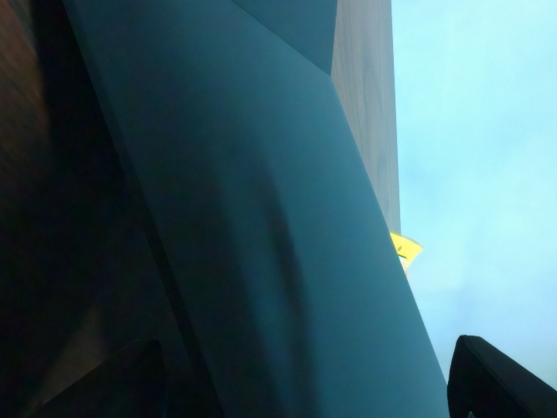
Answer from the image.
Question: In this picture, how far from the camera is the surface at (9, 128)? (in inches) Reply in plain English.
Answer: The camera sees the surface at (9, 128) at a depth of 3.6 inches.

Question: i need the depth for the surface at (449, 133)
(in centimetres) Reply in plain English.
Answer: From the lens, the surface at (449, 133) is about 63.6 centimetres away.

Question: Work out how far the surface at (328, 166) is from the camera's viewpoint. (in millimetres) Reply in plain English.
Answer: The z-distance from the camera to the surface at (328, 166) is 192 millimetres.

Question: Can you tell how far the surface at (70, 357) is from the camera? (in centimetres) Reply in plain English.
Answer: The z-distance from the camera to the surface at (70, 357) is 11.0 centimetres.

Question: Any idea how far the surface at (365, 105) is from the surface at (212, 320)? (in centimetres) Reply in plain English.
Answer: The distance of the surface at (365, 105) from the surface at (212, 320) is about 32.2 centimetres.

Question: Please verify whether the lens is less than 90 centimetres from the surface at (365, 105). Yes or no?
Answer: yes

